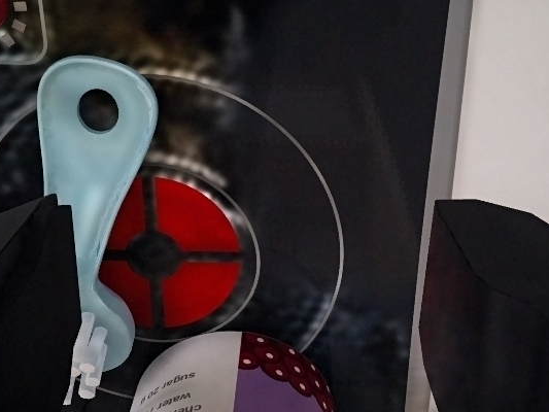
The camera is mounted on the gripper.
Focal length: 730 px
Compute the depth of the light blue brush seen at [80, 155] in camera coordinates.
7.7 inches
How far is pixel [216, 109] from me, looking through this camera?
7.6 inches
What's the 3D distance pixel [493, 327] to the light blue brush seen at [80, 155]?
5.7 inches
Is pixel [91, 405] nearer the camera than pixel [420, 81], or is it the reverse?
pixel [420, 81]
For pixel [493, 327] and pixel [532, 61], which is farther from the camera?
pixel [532, 61]
